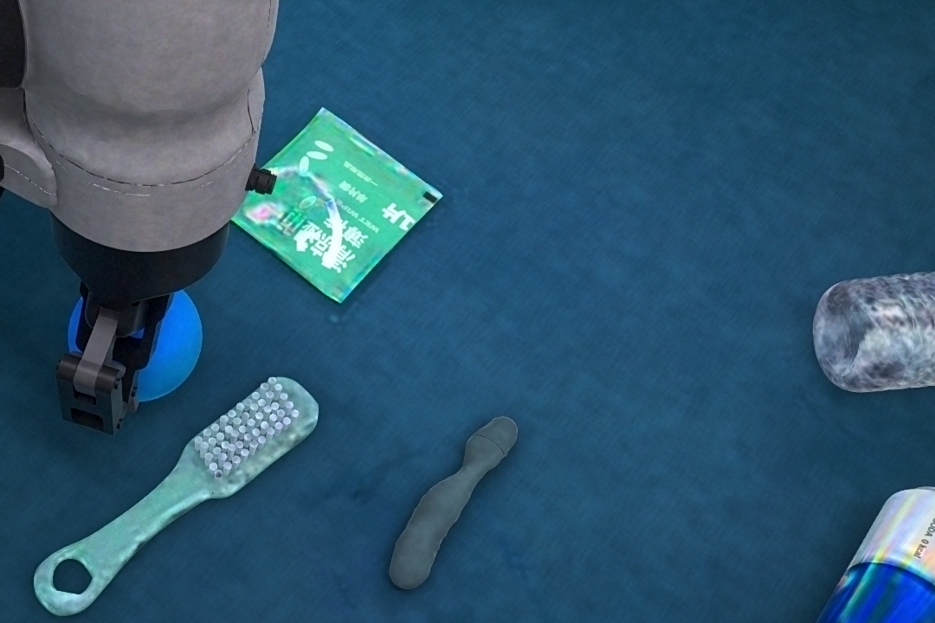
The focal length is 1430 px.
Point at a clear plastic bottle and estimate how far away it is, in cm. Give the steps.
Pixel: (854, 334)
Endpoints: (892, 275), (902, 389)
Size in pixels = √((902 - 892)² + (389 - 275)²) = 114 px
Physical size ≈ 6.3 cm
Distance from the camera = focal length × physical size / size in pixels = 1430 × 6.3 / 114 = 79.0 cm
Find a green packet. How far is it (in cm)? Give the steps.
Pixel: (316, 223)
Endpoints: (273, 157), (391, 250)
Size in pixels = √((391 - 273)² + (250 - 157)²) = 150 px
Physical size ≈ 8.7 cm
Distance from the camera = focal length × physical size / size in pixels = 1430 × 8.7 / 150 = 82.9 cm
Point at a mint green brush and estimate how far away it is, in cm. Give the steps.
Pixel: (273, 430)
Endpoints: (40, 602), (307, 392)
Size in pixels = √((307 - 40)² + (602 - 392)²) = 340 px
Physical size ≈ 16.8 cm
Distance from the camera = focal length × physical size / size in pixels = 1430 × 16.8 / 340 = 70.7 cm
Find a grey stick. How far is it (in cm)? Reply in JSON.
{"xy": [441, 501], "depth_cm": 71.2}
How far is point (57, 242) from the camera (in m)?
0.59
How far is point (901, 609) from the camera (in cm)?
68.0
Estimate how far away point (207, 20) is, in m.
0.45
